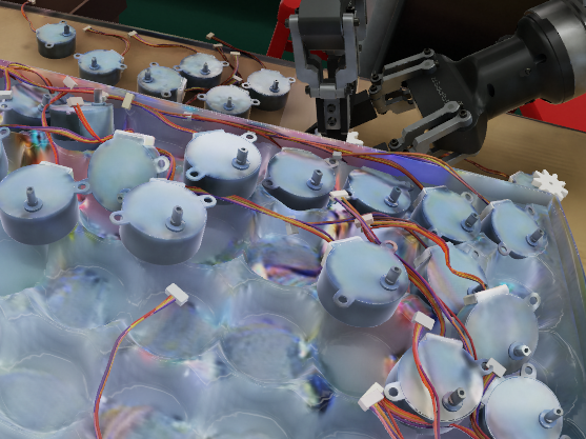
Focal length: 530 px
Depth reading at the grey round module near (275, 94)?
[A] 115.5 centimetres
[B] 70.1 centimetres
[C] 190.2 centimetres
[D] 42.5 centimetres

D

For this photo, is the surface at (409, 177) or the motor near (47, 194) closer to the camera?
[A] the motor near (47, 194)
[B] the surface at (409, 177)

A

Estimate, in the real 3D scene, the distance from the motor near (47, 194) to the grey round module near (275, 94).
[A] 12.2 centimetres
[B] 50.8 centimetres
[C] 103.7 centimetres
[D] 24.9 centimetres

D

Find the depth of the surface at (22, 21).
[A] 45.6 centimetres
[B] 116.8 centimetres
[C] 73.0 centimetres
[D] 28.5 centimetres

A

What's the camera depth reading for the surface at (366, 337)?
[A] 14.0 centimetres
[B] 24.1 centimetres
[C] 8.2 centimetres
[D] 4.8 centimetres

B

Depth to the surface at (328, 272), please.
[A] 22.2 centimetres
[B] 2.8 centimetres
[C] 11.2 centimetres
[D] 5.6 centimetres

A

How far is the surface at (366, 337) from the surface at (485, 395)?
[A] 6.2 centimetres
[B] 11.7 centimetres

A

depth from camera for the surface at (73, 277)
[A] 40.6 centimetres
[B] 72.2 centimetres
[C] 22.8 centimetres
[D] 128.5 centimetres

C

